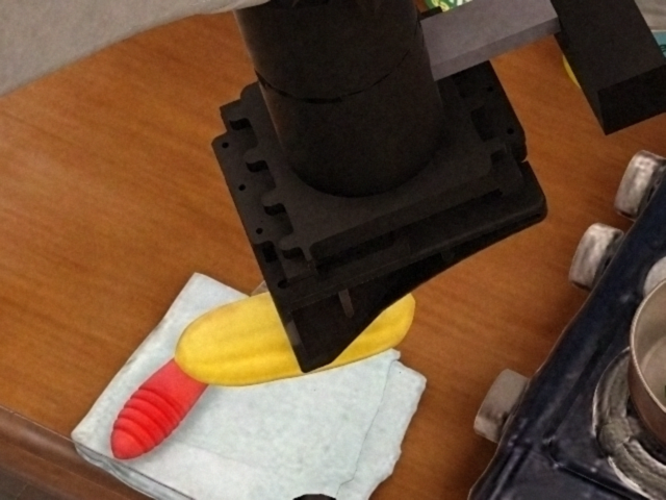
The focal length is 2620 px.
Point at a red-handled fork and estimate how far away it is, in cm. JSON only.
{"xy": [160, 409], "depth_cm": 104.1}
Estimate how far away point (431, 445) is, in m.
1.06
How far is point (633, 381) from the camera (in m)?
1.00
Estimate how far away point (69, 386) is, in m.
1.07
